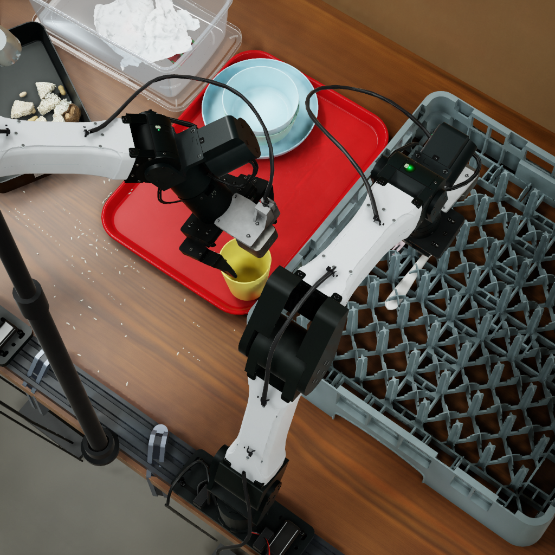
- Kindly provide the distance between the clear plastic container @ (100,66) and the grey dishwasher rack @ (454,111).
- 2 ft
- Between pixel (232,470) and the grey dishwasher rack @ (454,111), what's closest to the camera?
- Pixel (232,470)
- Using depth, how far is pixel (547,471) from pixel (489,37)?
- 2 ft
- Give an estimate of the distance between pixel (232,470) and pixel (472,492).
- 1 ft
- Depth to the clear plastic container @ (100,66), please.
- 6 ft
